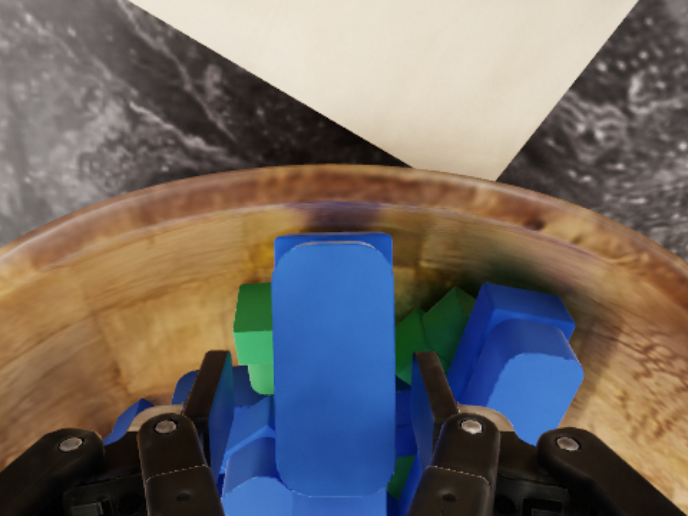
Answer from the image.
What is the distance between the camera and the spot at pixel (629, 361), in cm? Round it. 24 cm.
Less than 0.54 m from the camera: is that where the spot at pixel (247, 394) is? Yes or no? Yes.
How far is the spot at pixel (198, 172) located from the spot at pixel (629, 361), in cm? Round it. 19 cm.
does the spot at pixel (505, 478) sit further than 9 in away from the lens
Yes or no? No.
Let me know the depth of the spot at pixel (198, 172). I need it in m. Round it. 0.24 m.
